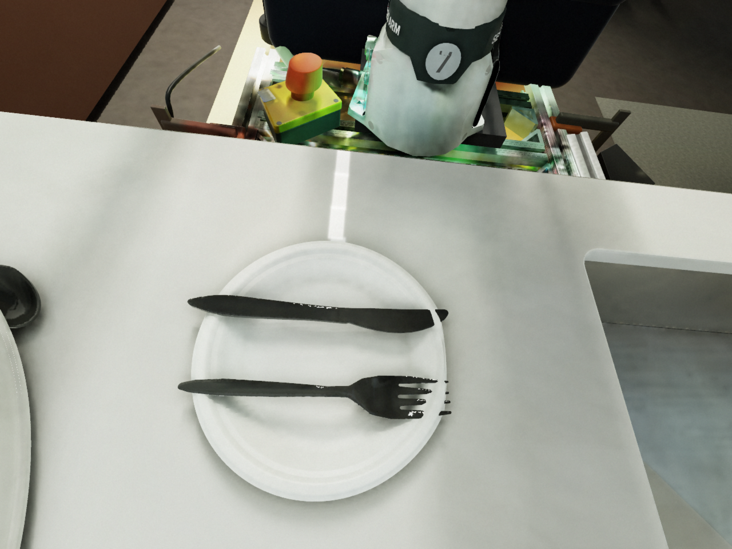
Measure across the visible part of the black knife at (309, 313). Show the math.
Actual size: about 15.0 cm
Edges: (189, 305), (433, 323)
Size in pixels = sqrt((433 - 189)^2 + (323 - 305)^2) = 245 px
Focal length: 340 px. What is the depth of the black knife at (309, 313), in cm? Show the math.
Distance = focal length * actual size / size in pixels = 340 * 15.0 / 245 = 20.8 cm
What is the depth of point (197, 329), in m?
0.21
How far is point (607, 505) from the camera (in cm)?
18.9
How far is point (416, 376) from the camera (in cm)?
20.7
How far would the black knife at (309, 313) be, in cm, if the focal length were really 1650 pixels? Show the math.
Distance = focal length * actual size / size in pixels = 1650 * 15.0 / 245 = 101.0 cm
